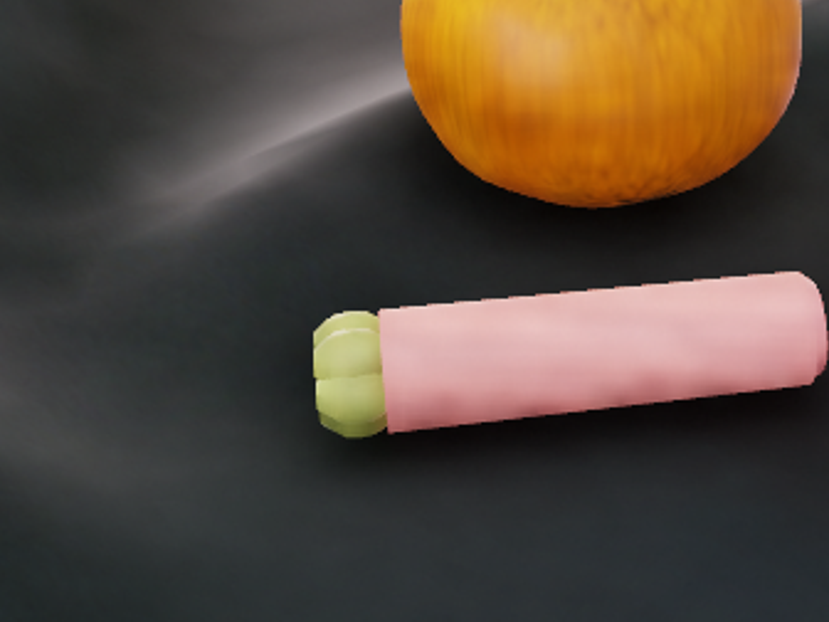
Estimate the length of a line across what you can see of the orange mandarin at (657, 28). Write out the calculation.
Physical size: about 5.1 cm
Opposite edges: (402, 28), (801, 28)
Size in the image = 801 - 402 = 399 px
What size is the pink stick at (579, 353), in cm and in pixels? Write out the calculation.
Physical size: about 5.4 cm
Opposite edges: (317, 377), (826, 331)
Size in the image = sqrt((826 - 317)^2 + (377 - 331)^2) = 511 px
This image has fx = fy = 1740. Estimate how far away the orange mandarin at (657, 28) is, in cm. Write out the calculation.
Distance = focal length * physical size / size in the image = 1740 * 5.1 / 399 = 22.2 cm
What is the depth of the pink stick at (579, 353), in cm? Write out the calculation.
Distance = focal length * physical size / size in the image = 1740 * 5.4 / 511 = 18.4 cm
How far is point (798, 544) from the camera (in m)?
0.173
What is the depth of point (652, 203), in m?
0.237
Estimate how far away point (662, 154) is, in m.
0.216
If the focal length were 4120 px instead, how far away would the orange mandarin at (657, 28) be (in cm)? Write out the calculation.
Distance = focal length * physical size / size in the image = 4120 * 5.1 / 399 = 52.7 cm
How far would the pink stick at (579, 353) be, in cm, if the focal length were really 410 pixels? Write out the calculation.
Distance = focal length * physical size / size in the image = 410 * 5.4 / 511 = 4.3 cm
